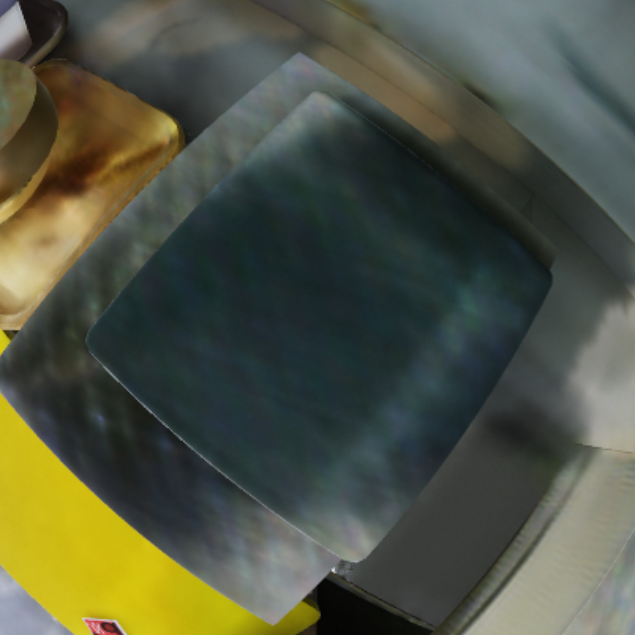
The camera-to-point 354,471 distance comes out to 0.137 m.
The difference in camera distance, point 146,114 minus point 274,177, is 0.100 m.
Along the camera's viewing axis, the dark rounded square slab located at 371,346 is 0.143 m out.
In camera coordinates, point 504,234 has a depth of 0.155 m.
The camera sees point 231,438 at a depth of 0.135 m.
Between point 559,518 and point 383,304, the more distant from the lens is point 559,518.
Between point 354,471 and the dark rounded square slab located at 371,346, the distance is 0.044 m.
